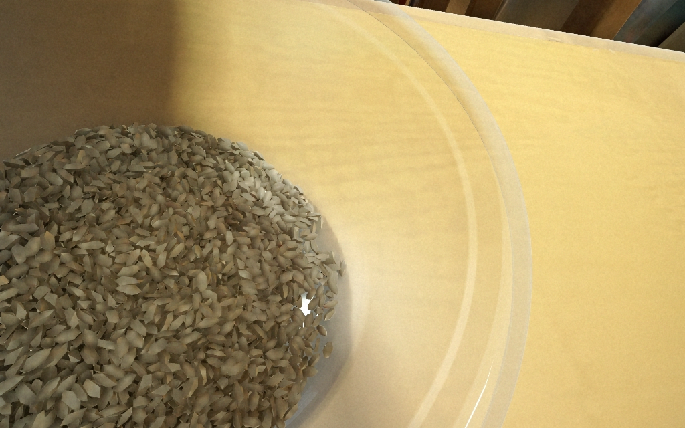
Depth estimate for the spot at x=340, y=262, please. (in inches) -> About 5.1 inches from the camera.
Quick one: the spot at x=574, y=125 nearer the lens than the spot at x=334, y=309? -> nope
Is it the case that the spot at x=616, y=190 lies farther from the camera than the spot at x=609, y=418? -> yep
Okay, the spot at x=47, y=399 versus the spot at x=565, y=148: which one's closer to the camera? -> The spot at x=47, y=399, by the look of it.
How far is the spot at x=565, y=148 from the spot at x=334, y=309 in inches? -> My estimate is 6.7 inches.
